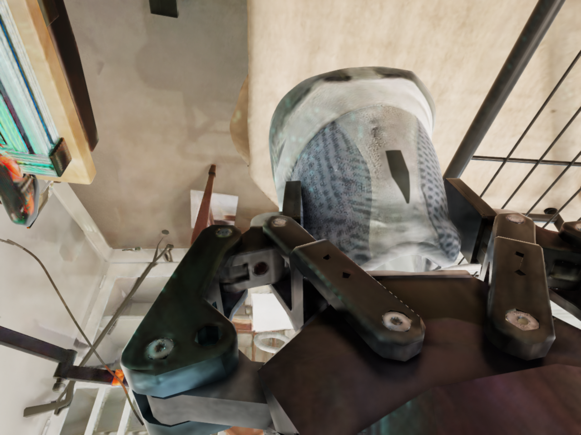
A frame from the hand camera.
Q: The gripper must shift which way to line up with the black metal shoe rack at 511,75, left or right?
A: right
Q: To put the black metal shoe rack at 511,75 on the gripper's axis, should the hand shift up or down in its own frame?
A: up
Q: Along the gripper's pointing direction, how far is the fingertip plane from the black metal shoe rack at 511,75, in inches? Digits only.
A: 4.2
